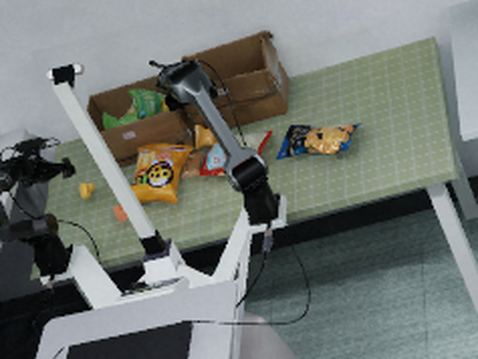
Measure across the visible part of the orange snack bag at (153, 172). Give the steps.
Physical size ≈ 12.8 cm
Opposite edges: (135, 169), (179, 177)
Size in pixels = √((179 - 135)² + (177 - 169)²) = 45 px
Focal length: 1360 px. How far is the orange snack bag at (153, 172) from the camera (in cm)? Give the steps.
Distance from the camera = focal length · physical size / size in pixels = 1360 · 12.8 / 45 = 386.8 cm
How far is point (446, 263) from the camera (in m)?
4.197
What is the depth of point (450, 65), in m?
4.063
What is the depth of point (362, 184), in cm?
360.0
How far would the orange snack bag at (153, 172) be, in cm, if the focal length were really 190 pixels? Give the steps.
Distance from the camera = focal length · physical size / size in pixels = 190 · 12.8 / 45 = 54.0 cm
